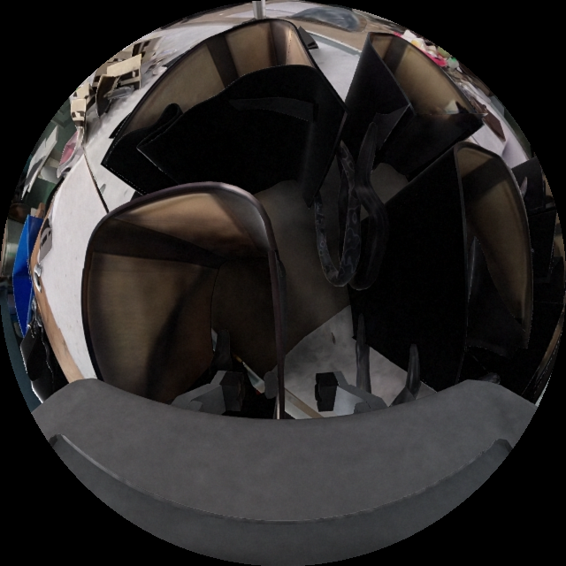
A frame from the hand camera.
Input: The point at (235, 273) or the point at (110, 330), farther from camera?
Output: The point at (235, 273)
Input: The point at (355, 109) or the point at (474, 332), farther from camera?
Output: The point at (355, 109)
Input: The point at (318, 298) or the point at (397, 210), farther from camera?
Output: The point at (318, 298)
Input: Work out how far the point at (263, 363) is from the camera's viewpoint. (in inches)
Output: Approximately 11.7 inches
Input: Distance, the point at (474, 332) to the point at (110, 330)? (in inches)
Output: Approximately 12.4 inches
